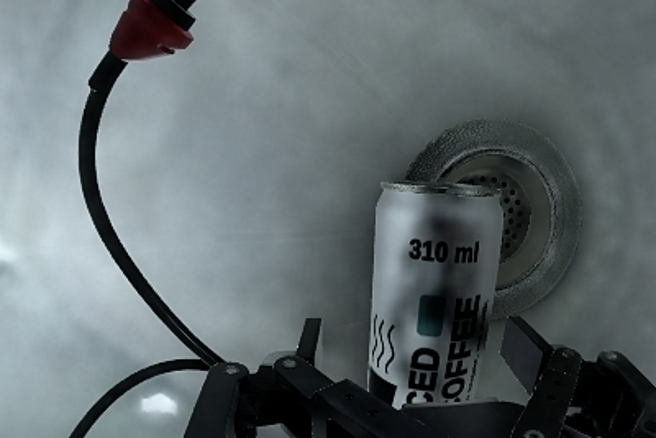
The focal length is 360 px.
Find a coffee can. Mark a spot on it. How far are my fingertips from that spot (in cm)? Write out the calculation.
Where the fingertips would meet: at (409, 326), depth ≈ 17.0 cm
Coffee can: at (423, 281), depth ≈ 13.5 cm
Forward = object depth − fingertip depth = 13.5 − 17.0 = -3.5 cm
Right of the fingertips ≈ -0.1 cm
Down from the fingertips ≈ -2.5 cm
Distance = √(forward² + right² + down²) = √((-3.5)² + (-0.1)² + (-2.5)²) = 4.3 cm
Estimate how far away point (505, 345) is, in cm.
15.3
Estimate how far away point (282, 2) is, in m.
0.153
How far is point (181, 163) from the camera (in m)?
0.175
